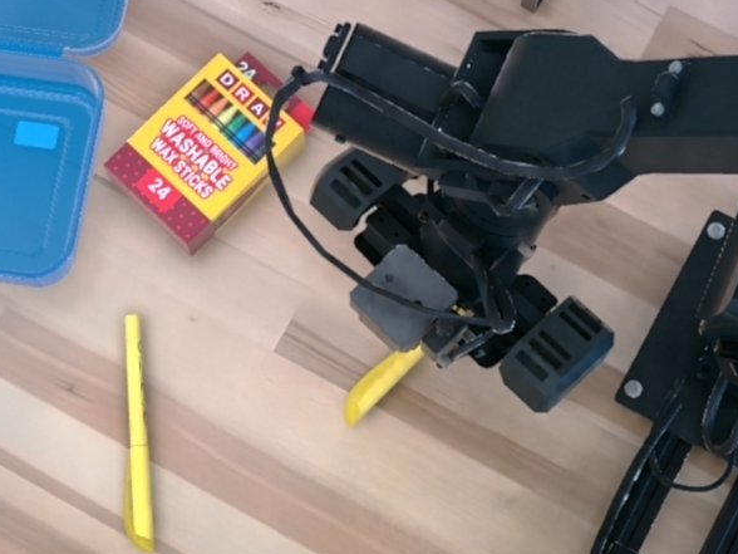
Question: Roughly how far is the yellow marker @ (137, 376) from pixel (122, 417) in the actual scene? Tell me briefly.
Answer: The distance is about 1.0 inches.

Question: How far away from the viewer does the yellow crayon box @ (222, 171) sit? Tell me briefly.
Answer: That's 41.7 inches.

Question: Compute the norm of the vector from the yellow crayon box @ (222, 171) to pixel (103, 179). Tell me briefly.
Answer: I get 3.2 inches.

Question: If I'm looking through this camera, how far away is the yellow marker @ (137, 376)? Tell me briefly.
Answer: Looks like 41.3 inches.

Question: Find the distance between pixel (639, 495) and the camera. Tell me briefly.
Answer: 40.1 inches from the camera.

